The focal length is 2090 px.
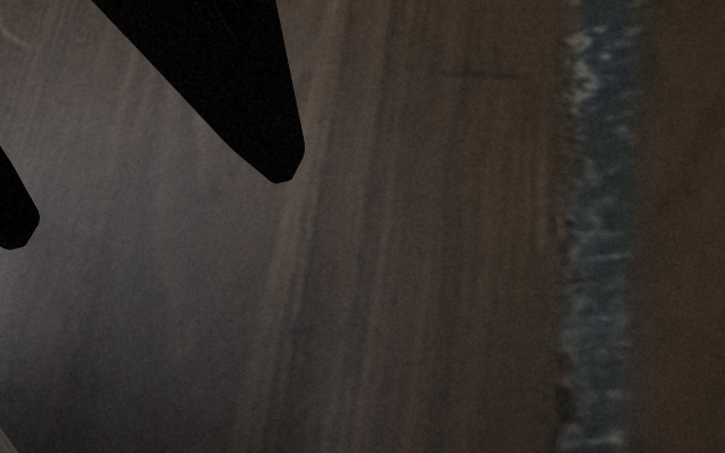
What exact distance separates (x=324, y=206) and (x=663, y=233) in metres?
0.087

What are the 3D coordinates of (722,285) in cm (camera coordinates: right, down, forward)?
(9.0, 1.5, 52.4)

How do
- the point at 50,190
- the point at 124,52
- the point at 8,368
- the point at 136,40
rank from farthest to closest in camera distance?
the point at 124,52 > the point at 50,190 > the point at 8,368 > the point at 136,40

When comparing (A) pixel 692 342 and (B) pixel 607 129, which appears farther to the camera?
(B) pixel 607 129

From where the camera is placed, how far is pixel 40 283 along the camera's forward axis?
20.54 inches

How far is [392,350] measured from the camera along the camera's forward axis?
1.670ft

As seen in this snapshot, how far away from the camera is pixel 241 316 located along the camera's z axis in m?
0.516

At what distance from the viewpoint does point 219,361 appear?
0.506 m

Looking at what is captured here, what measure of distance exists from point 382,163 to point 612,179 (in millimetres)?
61

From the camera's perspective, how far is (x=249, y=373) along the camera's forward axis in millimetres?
504

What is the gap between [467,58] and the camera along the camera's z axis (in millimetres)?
578

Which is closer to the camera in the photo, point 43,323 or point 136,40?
point 136,40

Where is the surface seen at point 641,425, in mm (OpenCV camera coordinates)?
(66, 47, 495)

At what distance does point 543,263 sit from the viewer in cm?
52.8

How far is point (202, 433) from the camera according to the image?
492 mm

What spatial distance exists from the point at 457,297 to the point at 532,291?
0.75 inches

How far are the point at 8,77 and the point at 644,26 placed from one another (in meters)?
0.178

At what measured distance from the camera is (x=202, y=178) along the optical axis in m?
0.547

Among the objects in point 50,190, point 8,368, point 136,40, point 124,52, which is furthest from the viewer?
point 124,52

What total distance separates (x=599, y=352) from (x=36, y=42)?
184 mm

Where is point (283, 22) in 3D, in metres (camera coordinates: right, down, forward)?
(-0.022, -0.058, 0.587)

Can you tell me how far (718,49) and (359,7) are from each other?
0.333 ft

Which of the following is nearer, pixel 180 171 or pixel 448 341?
pixel 448 341
